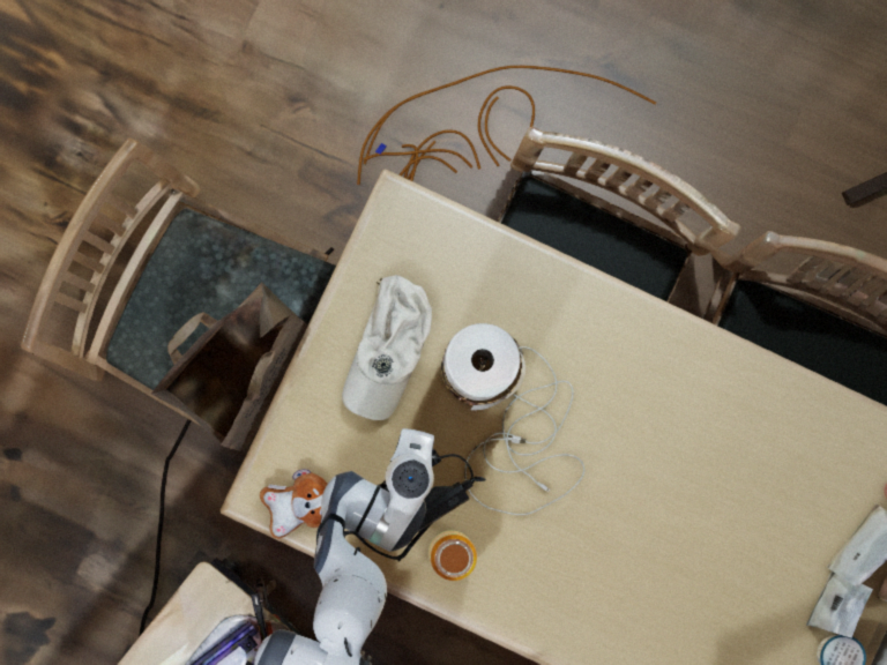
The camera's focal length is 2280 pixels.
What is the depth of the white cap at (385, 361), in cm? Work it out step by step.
Actual size ≈ 27.9 cm
Endpoints: (368, 417), (411, 282)
Apparent size = √((411 − 368)² + (417 − 282)²) = 142 px
Distance from the camera = focal length × actual size ÷ apparent size = 2280 × 27.9 ÷ 142 = 448.0 cm
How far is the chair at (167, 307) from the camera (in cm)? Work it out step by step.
Actual size ≈ 42.4 cm
Endpoints: (123, 380), (226, 211)
Apparent size = √((226 − 123)² + (380 − 211)²) = 198 px
Distance from the camera = focal length × actual size ÷ apparent size = 2280 × 42.4 ÷ 198 = 488.2 cm
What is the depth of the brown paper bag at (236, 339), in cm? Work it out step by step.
Actual size ≈ 31.7 cm
Endpoints: (196, 420), (264, 284)
Apparent size = √((264 − 196)² + (420 − 284)²) = 152 px
Distance from the camera = focal length × actual size ÷ apparent size = 2280 × 31.7 ÷ 152 = 475.5 cm
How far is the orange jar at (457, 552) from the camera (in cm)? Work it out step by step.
Actual size ≈ 8.9 cm
Endpoints: (432, 565), (473, 545)
Apparent size = √((473 − 432)² + (565 − 545)²) = 46 px
Distance from the camera = focal length × actual size ÷ apparent size = 2280 × 8.9 ÷ 46 = 441.1 cm
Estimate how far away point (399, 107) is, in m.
5.33
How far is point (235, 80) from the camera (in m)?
5.32
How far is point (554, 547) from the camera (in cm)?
453.2
